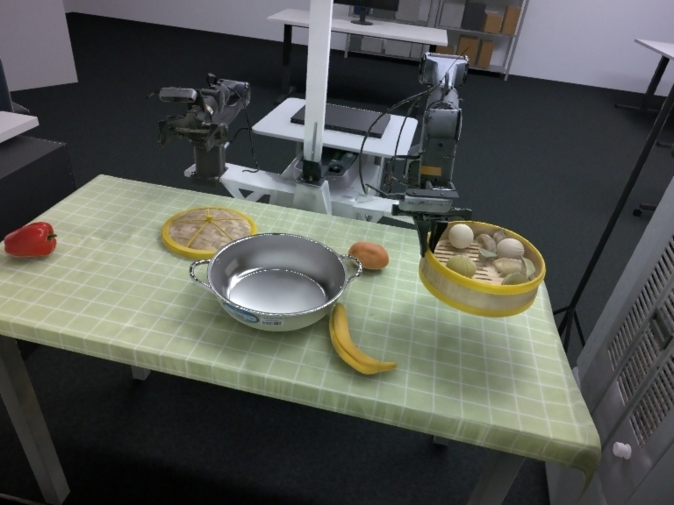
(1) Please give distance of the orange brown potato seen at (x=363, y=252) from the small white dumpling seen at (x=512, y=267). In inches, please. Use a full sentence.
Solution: The direct distance between the orange brown potato seen at (x=363, y=252) and the small white dumpling seen at (x=512, y=267) works out to 12.9 inches.
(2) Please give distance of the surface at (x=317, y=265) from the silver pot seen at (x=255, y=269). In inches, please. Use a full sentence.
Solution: The direct distance between the surface at (x=317, y=265) and the silver pot seen at (x=255, y=269) works out to 5.4 inches.
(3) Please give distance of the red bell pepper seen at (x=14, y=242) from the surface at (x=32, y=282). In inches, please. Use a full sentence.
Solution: The direct distance between the red bell pepper seen at (x=14, y=242) and the surface at (x=32, y=282) works out to 4.0 inches.
